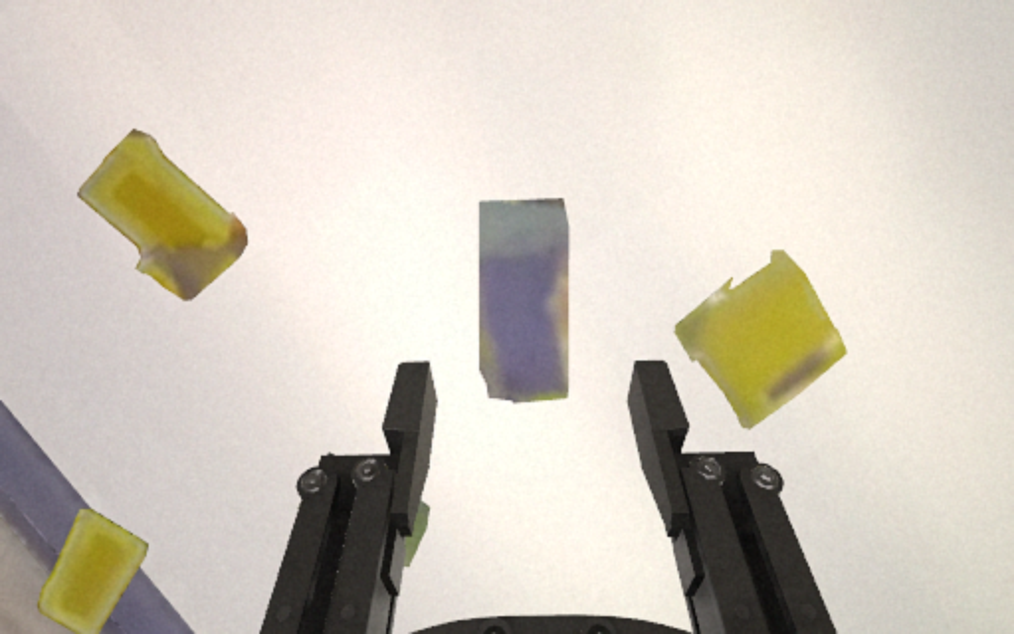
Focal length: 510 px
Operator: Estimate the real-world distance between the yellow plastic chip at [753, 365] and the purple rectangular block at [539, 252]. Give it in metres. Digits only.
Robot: 0.068
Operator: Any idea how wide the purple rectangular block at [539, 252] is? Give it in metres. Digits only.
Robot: 0.025
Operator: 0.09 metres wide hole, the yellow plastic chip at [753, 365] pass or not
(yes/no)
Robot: Yes.
